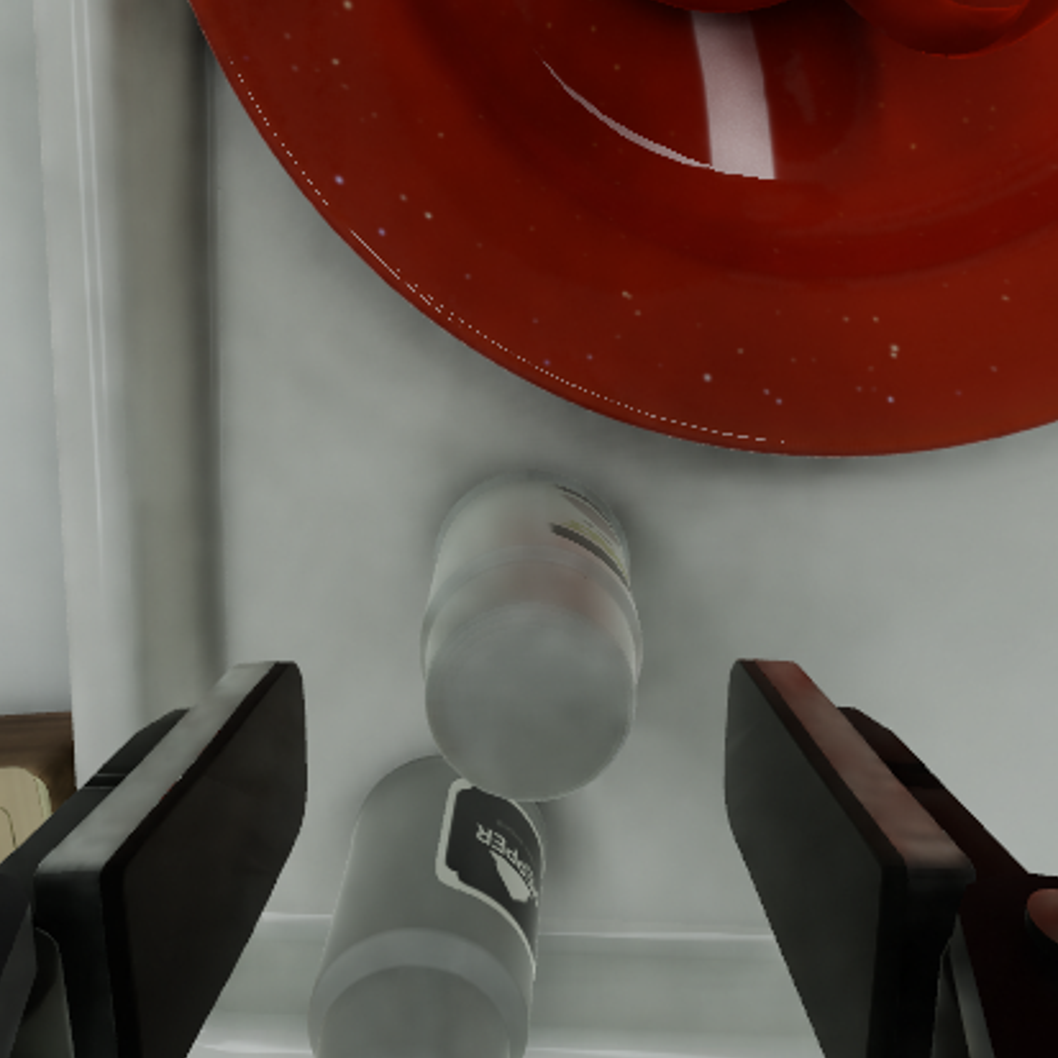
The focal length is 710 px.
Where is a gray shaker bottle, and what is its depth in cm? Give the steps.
Position in the image: (449, 913)
Edges: (338, 898), (537, 930)
Span in the image = √((537 - 338)² + (930 - 898)²) = 202 px
True span ≈ 3.9 cm
Depth = focal length × true span / span in the image = 710 × 3.9 / 202 = 13.7 cm
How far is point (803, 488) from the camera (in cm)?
16.2
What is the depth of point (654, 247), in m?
0.14
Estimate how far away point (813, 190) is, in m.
0.15
